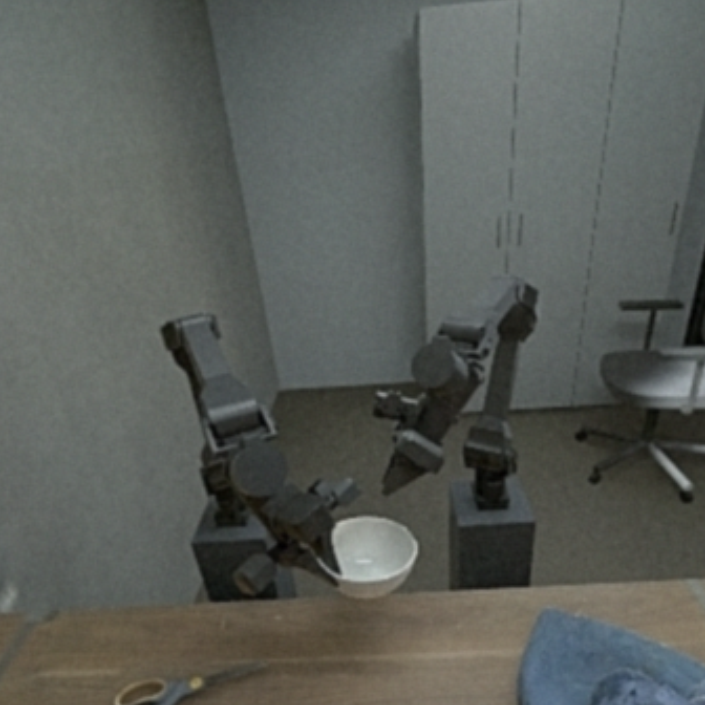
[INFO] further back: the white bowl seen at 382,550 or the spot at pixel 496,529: spot at pixel 496,529
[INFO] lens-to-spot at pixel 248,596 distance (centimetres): 100.6
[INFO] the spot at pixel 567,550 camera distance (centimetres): 195.6
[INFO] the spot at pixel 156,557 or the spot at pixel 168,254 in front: spot at pixel 156,557
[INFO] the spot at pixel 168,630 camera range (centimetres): 77.0
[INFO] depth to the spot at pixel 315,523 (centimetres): 58.0
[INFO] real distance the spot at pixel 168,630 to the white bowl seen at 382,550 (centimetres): 35.6
